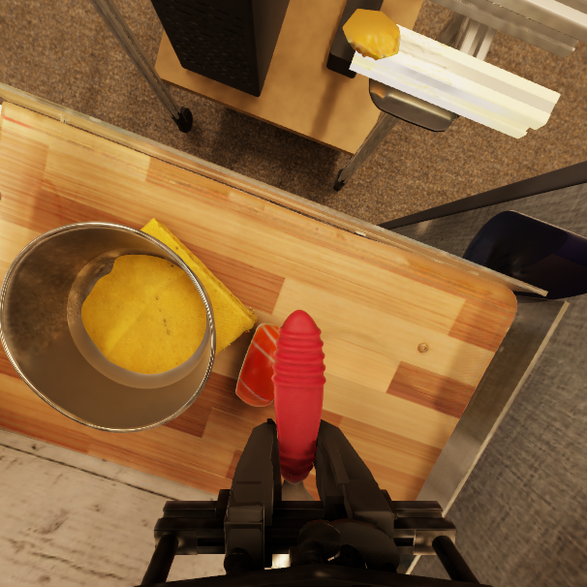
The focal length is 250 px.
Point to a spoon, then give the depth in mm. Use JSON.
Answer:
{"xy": [293, 355], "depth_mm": 106}

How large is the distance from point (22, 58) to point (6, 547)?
3.359ft

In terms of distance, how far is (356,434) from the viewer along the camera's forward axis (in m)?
0.203

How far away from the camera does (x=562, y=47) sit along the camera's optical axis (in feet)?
0.642

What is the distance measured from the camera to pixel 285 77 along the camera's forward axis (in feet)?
1.639

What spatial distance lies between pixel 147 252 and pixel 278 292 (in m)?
0.094

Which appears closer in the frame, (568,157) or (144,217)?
(144,217)

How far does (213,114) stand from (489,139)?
28.34 inches

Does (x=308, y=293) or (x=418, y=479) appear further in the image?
(x=418, y=479)

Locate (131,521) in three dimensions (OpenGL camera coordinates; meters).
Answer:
(-0.116, -0.162, -0.156)

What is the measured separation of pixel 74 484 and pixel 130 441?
0.042 meters

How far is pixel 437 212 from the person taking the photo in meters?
0.386

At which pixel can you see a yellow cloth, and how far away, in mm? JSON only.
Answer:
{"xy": [121, 314], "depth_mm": 167}

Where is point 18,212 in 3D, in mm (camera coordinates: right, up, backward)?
(-199, 58, -164)

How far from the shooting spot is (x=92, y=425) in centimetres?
13.0

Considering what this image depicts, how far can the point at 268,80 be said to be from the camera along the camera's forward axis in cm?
49.8

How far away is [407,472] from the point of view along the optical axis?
0.211 m

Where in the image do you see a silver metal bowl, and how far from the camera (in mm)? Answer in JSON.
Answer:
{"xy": [40, 271], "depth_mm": 129}

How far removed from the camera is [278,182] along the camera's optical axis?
0.683 meters

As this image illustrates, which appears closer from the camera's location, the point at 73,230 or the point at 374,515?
the point at 374,515
